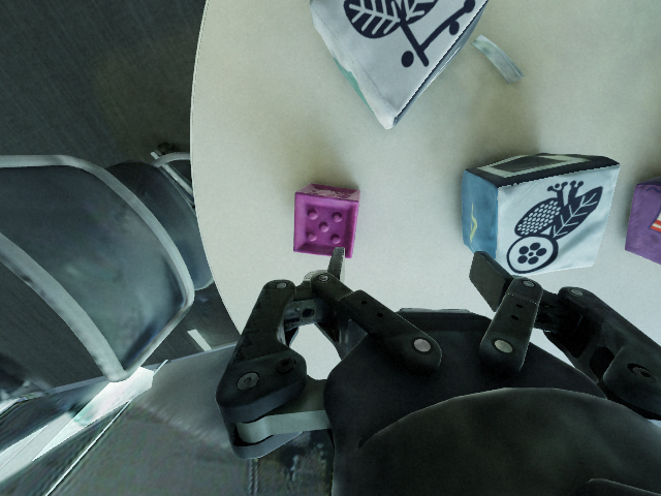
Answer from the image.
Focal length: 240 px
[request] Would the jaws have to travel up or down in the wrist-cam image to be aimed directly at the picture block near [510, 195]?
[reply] up
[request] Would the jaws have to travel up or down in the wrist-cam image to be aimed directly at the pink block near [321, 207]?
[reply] up
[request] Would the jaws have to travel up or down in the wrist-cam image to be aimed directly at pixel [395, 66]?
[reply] up
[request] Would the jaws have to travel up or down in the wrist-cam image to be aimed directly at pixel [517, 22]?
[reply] up
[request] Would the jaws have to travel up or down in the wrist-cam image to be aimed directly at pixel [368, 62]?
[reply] up
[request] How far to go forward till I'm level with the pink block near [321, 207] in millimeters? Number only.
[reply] 47
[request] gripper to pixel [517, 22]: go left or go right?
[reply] right
